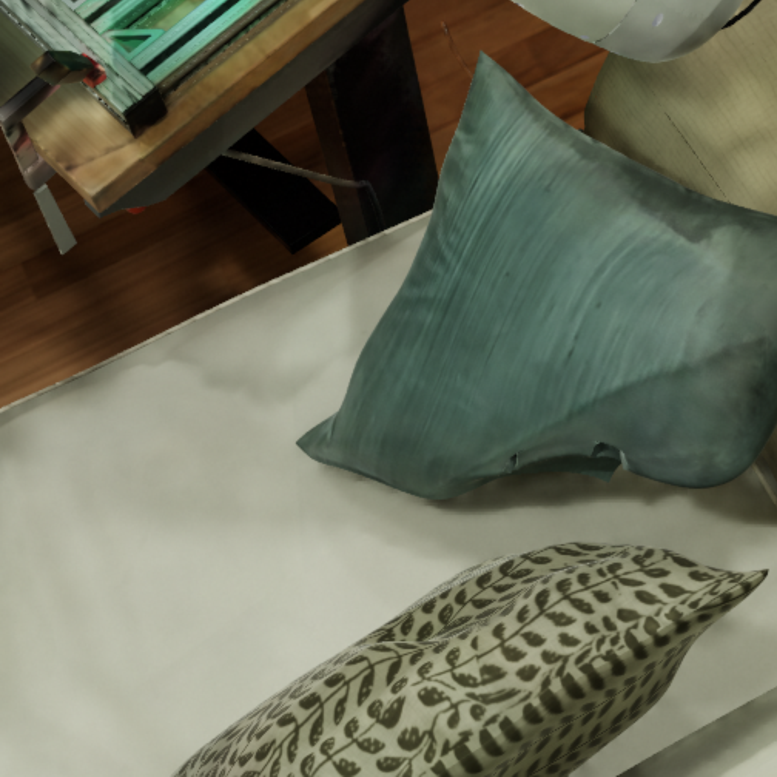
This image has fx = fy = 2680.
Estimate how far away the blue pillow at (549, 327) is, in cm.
226.5
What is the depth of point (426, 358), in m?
2.25
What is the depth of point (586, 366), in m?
2.19
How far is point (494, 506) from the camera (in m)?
2.36
